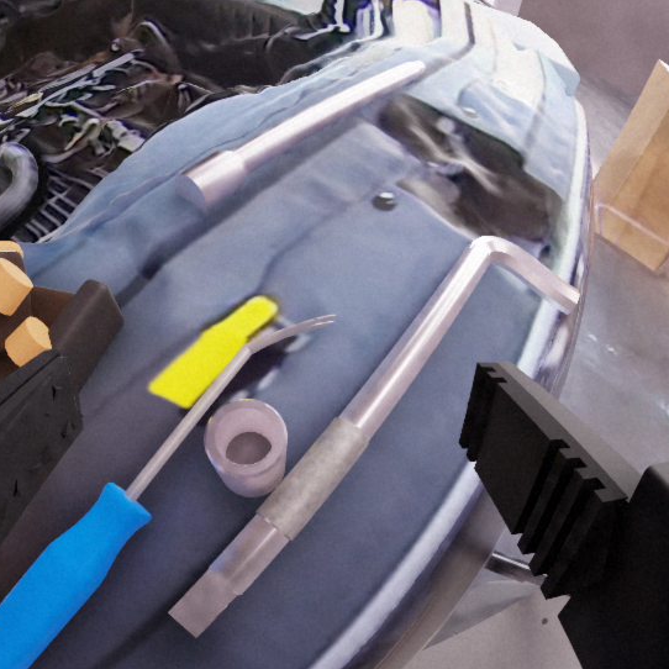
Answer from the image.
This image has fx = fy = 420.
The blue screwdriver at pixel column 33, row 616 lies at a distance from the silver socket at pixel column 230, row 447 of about 9.4 centimeters.
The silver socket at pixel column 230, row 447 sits 13.6 centimeters from the camera.
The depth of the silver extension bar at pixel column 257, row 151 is 19.7 centimeters.
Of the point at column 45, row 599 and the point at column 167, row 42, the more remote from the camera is the point at column 167, row 42.
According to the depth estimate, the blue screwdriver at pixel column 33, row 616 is 9.0 centimeters from the camera.
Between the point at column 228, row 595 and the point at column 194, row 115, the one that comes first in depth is the point at column 228, row 595.
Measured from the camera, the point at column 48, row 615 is 9.2 centimeters away.
